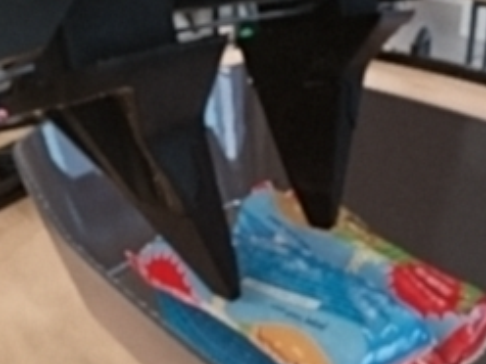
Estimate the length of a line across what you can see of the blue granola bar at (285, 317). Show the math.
Physical size ~ 3.2 cm
Edge pixels: (264, 349), (325, 260)
Size in the image = sqrt((325 - 264)**2 + (349 - 260)**2) = 108 px
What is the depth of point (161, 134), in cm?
8.3
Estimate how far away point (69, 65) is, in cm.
6.2
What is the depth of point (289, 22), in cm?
13.6
